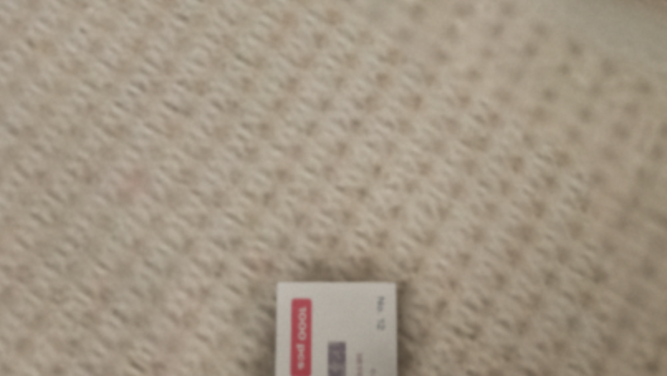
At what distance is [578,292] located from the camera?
0.169 meters

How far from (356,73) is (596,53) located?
7.2 cm

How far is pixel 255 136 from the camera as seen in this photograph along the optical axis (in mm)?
173

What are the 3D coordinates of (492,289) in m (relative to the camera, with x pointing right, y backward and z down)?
(0.044, -0.168, 0.028)

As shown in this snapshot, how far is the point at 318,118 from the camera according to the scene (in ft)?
0.574

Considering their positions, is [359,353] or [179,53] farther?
[179,53]

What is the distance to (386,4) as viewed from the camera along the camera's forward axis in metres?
0.183

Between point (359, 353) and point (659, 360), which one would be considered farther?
point (659, 360)

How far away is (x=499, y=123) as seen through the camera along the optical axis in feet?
0.579

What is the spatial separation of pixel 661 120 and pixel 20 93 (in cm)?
18.8

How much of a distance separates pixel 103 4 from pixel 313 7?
6.3 centimetres

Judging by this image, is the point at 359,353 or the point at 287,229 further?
the point at 287,229

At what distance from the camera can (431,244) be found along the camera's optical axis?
6.66 inches

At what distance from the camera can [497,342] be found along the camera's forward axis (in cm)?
16.5

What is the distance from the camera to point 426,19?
7.17 inches

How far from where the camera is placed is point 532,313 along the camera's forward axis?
0.547 ft

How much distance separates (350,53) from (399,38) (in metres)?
0.016

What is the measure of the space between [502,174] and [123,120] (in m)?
0.111

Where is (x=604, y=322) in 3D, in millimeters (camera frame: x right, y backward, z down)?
(75, -167, 37)

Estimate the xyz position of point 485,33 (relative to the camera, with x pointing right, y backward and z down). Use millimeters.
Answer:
(45, -182, -46)
